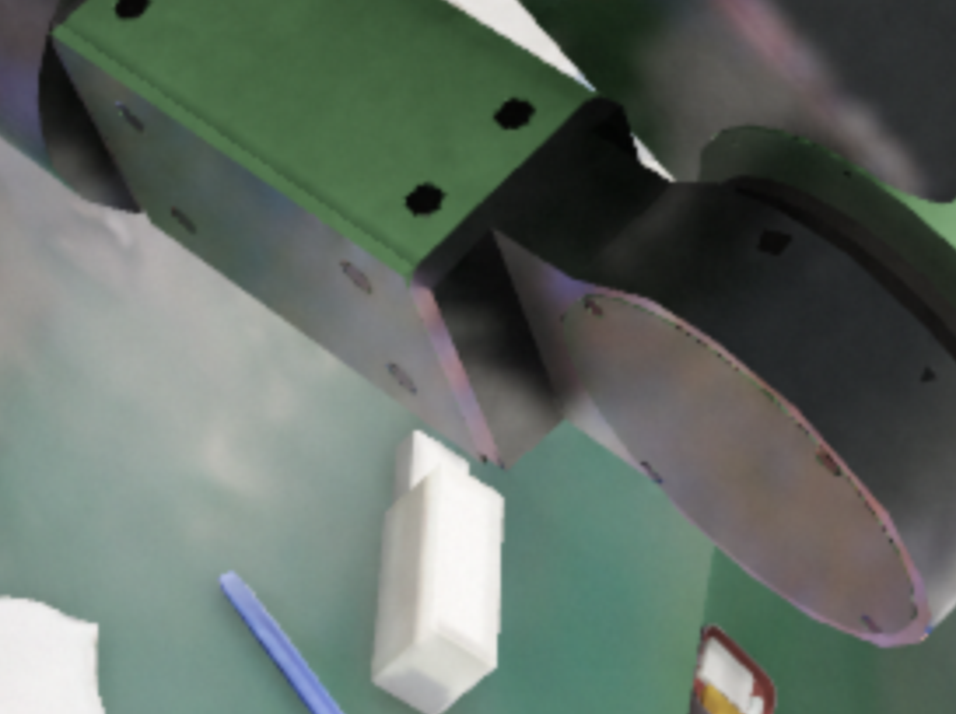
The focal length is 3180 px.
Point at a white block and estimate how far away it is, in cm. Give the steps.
Pixel: (428, 621)
Opposite edges: (380, 570), (500, 580)
Span in the image = √((500 - 380)² + (580 - 570)²) = 120 px
True span ≈ 4.0 cm
Depth = focal length × true span / span in the image = 3180 × 4.0 / 120 = 106.0 cm
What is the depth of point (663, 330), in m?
0.380
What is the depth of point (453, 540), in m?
0.996
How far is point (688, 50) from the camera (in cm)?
39.0
